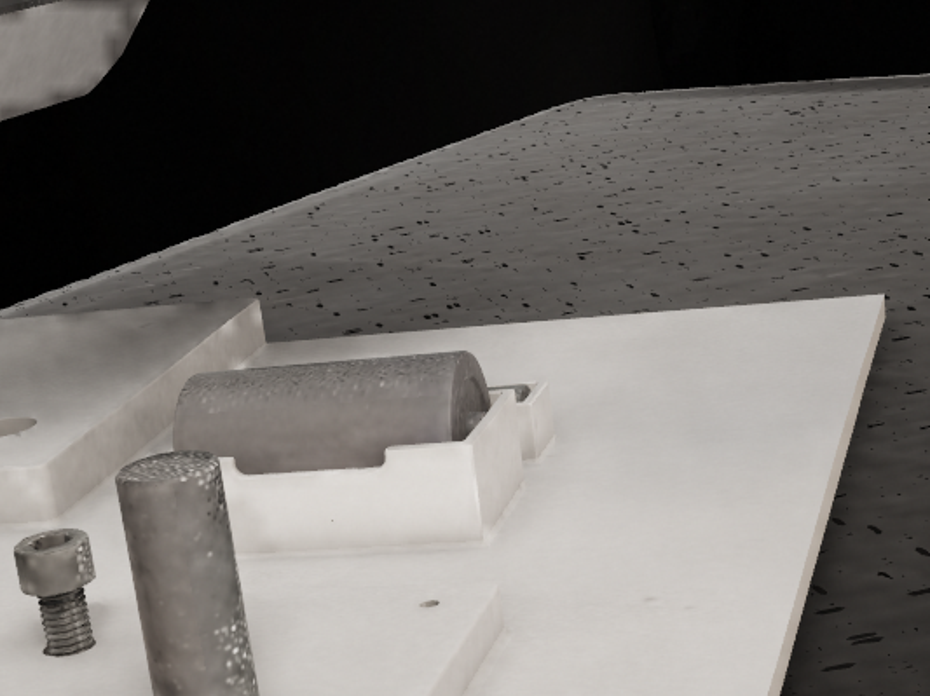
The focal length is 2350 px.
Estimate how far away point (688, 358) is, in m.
0.564
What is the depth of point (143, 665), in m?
0.387
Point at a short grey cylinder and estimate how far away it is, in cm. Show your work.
Location: (203, 623)
Opposite edges: (134, 587), (238, 569)
Apparent span = √((238 − 134)² + (587 − 569)²) = 106 px
Actual span ≈ 1.6 cm
Distance = focal length × actual span ÷ apparent span = 2350 × 1.6 ÷ 106 = 35.5 cm
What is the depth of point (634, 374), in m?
0.557
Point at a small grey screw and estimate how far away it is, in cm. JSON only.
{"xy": [61, 607], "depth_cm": 39.6}
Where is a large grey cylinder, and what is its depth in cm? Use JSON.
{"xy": [248, 414], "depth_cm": 46.4}
